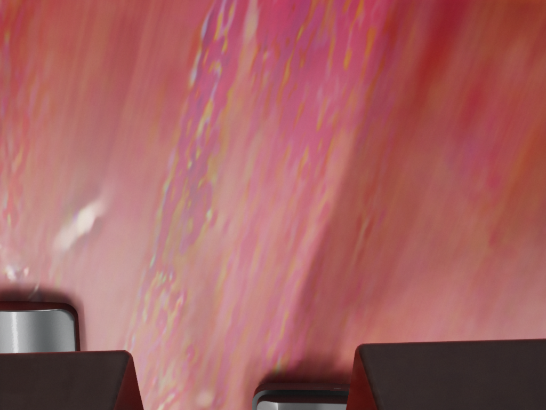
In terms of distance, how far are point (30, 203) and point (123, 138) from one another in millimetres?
33

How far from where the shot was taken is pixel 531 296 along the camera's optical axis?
0.606 ft

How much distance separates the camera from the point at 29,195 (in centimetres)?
18.4

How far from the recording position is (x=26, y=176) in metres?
0.183

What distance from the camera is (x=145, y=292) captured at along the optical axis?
0.189m

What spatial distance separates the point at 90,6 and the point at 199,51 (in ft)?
0.101

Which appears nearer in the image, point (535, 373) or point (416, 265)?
point (535, 373)

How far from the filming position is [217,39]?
173 mm

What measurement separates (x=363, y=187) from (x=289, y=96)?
0.032 meters

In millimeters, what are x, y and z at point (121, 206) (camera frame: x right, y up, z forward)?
(-43, 0, 184)

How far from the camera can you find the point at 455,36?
171mm

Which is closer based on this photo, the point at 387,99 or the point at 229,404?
the point at 387,99

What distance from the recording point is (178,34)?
17.3cm

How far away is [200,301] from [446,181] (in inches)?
3.04

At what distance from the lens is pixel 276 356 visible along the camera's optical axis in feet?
0.629

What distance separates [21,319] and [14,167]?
0.042 metres

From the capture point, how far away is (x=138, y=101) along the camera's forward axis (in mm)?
177

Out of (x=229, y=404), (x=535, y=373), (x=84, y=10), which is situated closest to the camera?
(x=535, y=373)

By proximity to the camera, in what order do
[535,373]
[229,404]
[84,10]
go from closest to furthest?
[535,373] < [84,10] < [229,404]

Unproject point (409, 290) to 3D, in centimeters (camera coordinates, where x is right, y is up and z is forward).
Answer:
(3.9, -2.4, 18.6)

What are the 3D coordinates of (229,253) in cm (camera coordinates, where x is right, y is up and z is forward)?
(-1.2, -1.4, 18.6)
